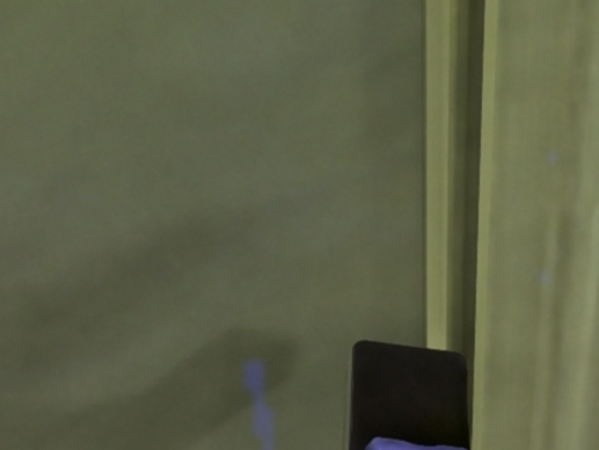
Comparing the surface at (534, 241) and the surface at (183, 50), the smaller distance from the camera belongs to the surface at (183, 50).
The distance from the surface at (82, 197) to the surface at (253, 53) is 41 mm.
Seen from the camera, the surface at (243, 84) lies at a depth of 298 mm.
